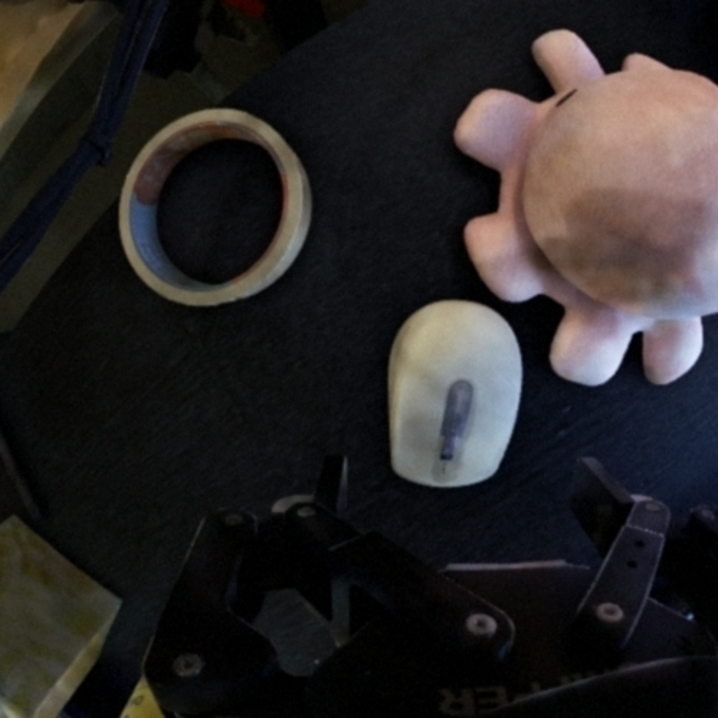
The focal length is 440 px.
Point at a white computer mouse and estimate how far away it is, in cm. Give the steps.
Pixel: (438, 410)
Edges: (388, 393), (519, 393)
Size in pixels = 519 - 388 = 131 px
Real size ~ 5.9 cm
Depth = focal length * real size / size in pixels = 440 * 5.9 / 131 = 19.8 cm
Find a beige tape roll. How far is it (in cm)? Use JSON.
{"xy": [137, 220], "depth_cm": 18.2}
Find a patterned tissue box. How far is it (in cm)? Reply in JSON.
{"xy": [10, 630], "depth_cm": 18.3}
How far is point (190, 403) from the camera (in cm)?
22.7
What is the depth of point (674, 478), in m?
0.233
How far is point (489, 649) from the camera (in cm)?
6.3
